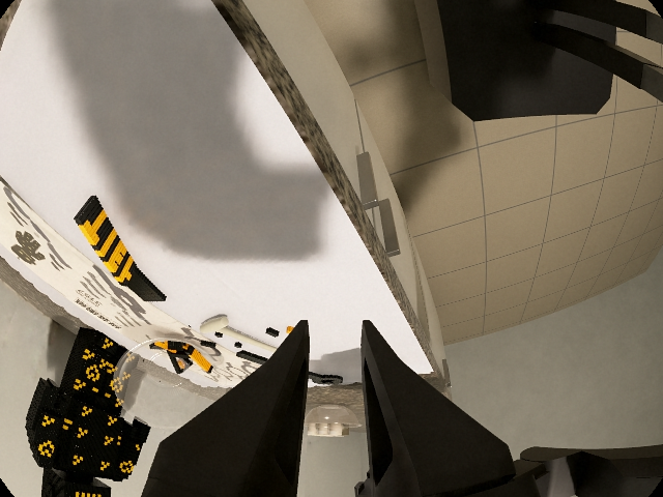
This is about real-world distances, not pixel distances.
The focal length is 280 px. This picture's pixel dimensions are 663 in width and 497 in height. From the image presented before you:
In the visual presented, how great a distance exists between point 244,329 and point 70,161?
9.00 inches

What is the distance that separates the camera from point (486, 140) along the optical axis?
920 mm

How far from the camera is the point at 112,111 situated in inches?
3.91

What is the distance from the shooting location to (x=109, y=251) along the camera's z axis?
15.9cm

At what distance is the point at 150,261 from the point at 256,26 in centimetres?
18.6

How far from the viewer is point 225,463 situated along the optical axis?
0.035 metres

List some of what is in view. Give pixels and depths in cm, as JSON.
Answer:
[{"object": "black block plate", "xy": [145, 294], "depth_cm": 22.4}, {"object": "cream hammer", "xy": [206, 326], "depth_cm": 25.8}]

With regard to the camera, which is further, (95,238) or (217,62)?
(95,238)

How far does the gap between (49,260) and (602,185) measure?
2.015 meters

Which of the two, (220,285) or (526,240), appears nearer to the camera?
(220,285)

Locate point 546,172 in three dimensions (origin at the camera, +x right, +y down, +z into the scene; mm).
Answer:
(1002, -355, 991)

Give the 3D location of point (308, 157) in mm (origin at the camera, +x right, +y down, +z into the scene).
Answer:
(-11, -43, 126)

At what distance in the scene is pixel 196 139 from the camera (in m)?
0.118

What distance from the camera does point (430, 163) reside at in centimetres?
102.3

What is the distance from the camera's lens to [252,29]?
92mm

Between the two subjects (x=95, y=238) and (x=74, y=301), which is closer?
(x=95, y=238)

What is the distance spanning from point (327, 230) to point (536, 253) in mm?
1801

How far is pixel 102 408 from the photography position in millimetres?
314
